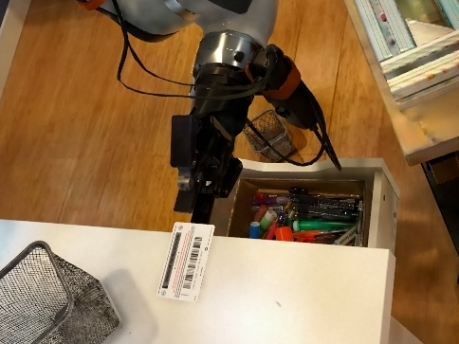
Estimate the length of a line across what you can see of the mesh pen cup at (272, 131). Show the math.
Actual span ≈ 13.5 cm
Edge pixels: (260, 113), (288, 154)
Span in the image = √((288 − 260)² + (154 − 113)²) = 50 px
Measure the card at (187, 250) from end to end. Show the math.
Actual span ≈ 8.5 cm
Edge pixels: (176, 299), (194, 223)
Span in the image = √((194 − 176)² + (299 − 223)²) = 78 px
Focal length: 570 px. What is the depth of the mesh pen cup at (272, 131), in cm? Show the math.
Distance from the camera = focal length × actual span ÷ span in the image = 570 × 13.5 ÷ 50 = 153.9 cm
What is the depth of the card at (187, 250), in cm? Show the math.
Distance from the camera = focal length × actual span ÷ span in the image = 570 × 8.5 ÷ 78 = 62.1 cm
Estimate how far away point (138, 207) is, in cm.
164.2
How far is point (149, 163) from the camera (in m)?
1.698
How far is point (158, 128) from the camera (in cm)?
174.3
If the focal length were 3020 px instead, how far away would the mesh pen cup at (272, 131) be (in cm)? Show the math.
Distance from the camera = focal length × actual span ÷ span in the image = 3020 × 13.5 ÷ 50 = 815.4 cm
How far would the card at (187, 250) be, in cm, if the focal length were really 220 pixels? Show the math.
Distance from the camera = focal length × actual span ÷ span in the image = 220 × 8.5 ÷ 78 = 24.0 cm
